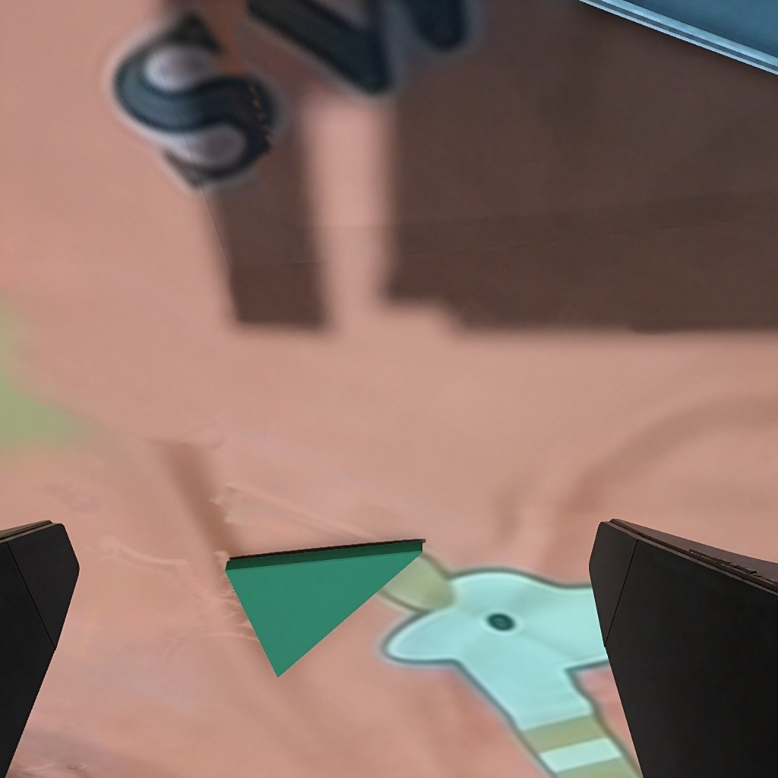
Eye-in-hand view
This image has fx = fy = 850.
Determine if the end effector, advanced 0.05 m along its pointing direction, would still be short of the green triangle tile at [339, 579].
yes
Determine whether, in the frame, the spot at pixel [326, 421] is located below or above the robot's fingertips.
above
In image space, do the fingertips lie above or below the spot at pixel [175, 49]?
below
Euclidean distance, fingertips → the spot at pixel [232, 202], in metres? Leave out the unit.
0.069
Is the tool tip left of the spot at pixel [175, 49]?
no
